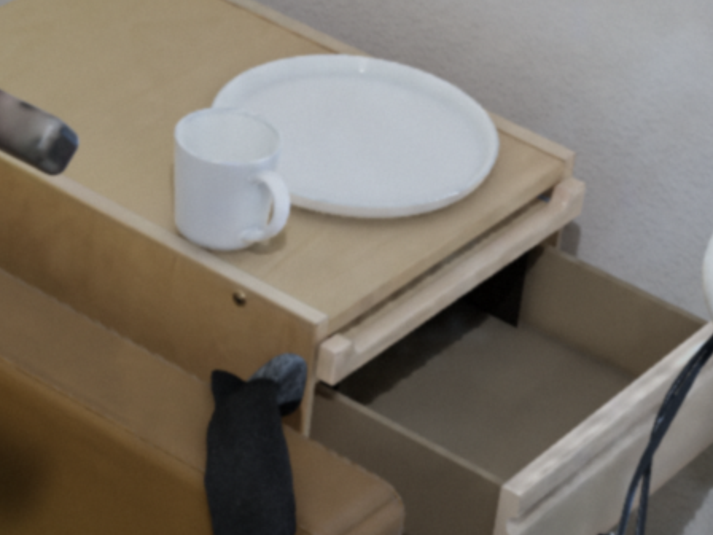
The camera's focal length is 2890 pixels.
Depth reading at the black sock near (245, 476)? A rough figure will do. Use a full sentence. The black sock near (245, 476) is at a depth of 7 ft.
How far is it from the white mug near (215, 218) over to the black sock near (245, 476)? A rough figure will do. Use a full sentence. The black sock near (245, 476) lies at a distance from the white mug near (215, 218) of about 1 ft.
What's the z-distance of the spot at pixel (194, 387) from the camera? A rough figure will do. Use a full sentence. Looking through the camera, the spot at pixel (194, 387) is about 8 ft away.
